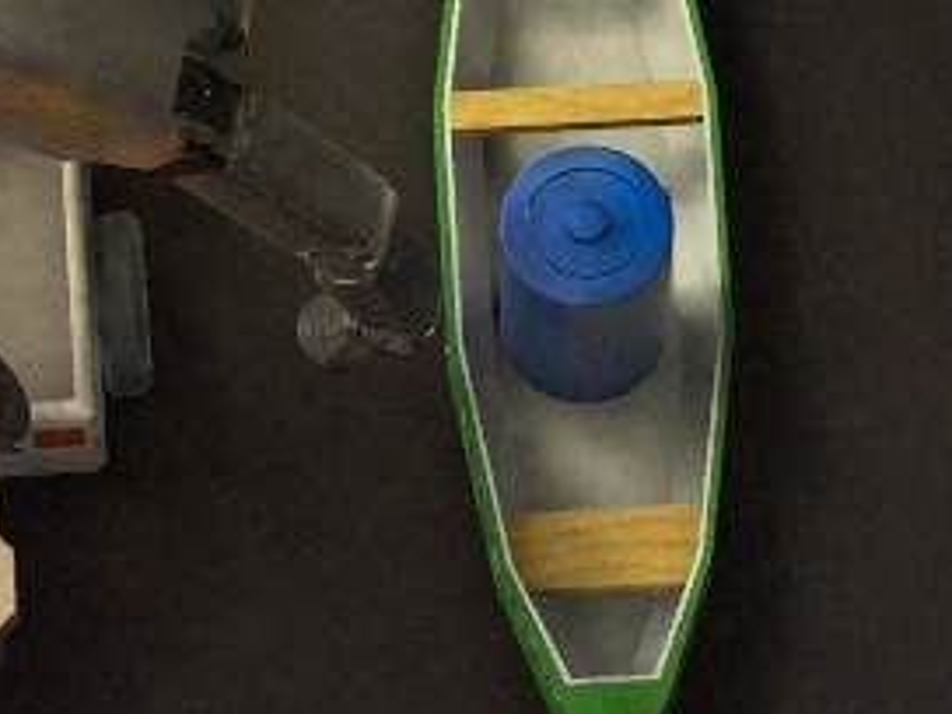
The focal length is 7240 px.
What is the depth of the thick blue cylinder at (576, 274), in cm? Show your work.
Physical size ≈ 3.2 cm
Edge pixels: (501, 274), (671, 274)
Size in pixels = 671 - 501 = 170 px
Distance = focal length · physical size / size in pixels = 7240 · 3.2 / 170 = 136.3 cm
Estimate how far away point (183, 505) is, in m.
1.43
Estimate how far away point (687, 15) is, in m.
1.43
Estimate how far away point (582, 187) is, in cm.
138.5
